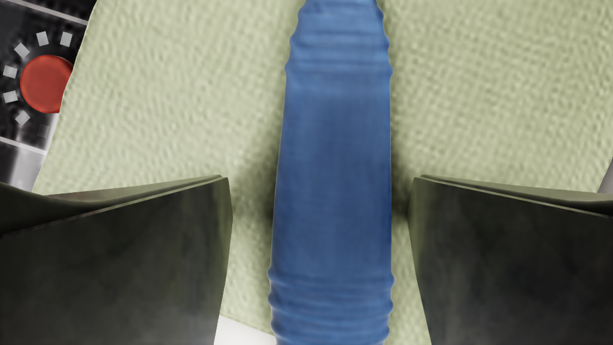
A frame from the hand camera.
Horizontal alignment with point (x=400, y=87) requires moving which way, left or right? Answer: right
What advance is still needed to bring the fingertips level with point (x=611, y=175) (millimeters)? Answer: 9 millimeters
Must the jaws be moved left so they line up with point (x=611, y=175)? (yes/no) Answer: no
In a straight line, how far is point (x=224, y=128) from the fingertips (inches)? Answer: 0.9 inches
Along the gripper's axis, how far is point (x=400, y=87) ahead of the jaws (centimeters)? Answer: 1.6 centimeters
